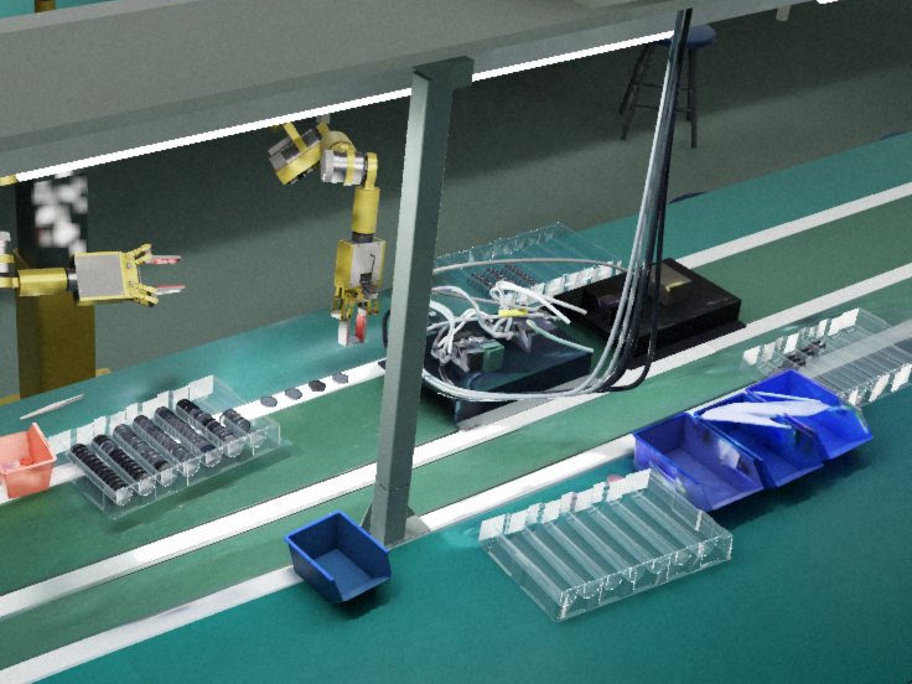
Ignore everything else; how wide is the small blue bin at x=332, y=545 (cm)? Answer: 14 cm
